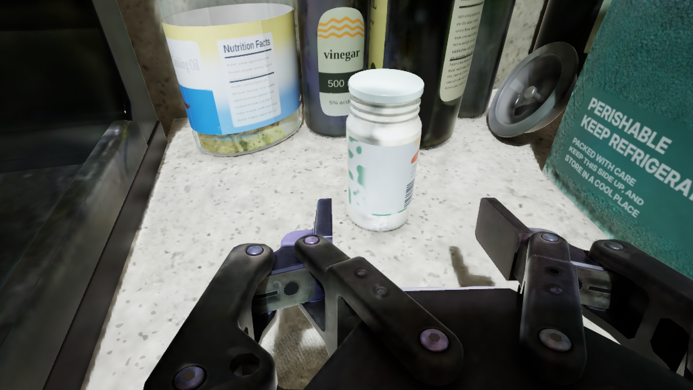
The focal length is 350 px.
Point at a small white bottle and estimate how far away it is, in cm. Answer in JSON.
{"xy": [390, 103], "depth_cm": 18.6}
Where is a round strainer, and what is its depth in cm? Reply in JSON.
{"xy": [509, 116], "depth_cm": 36.5}
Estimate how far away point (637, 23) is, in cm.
20.5
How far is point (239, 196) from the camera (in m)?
0.277
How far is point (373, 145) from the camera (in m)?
0.201
